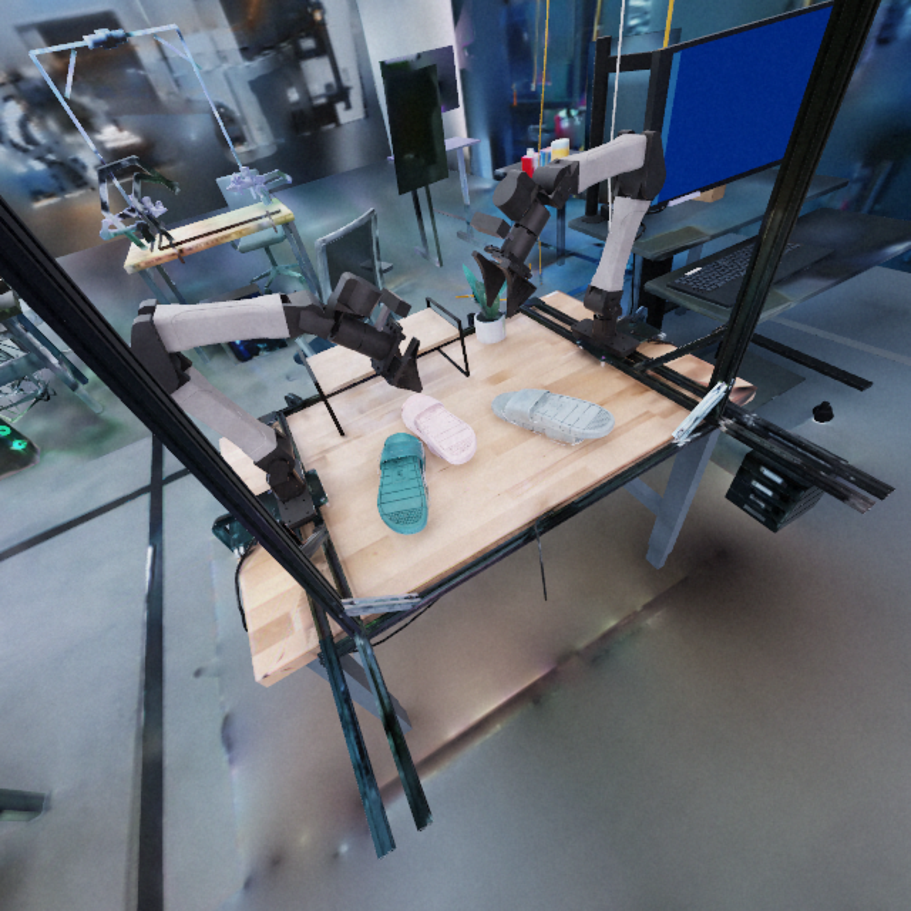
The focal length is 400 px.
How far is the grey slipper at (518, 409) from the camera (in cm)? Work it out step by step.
True size ≈ 9.0 cm
Endpoints: (516, 425), (521, 390)
Apparent size = √((521 − 516)² + (425 − 390)²) = 35 px
Depth = focal length × true size ÷ apparent size = 400 × 9.0 ÷ 35 = 102.9 cm
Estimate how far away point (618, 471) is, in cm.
86.7
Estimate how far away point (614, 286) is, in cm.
100.2
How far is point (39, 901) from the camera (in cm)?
118.3
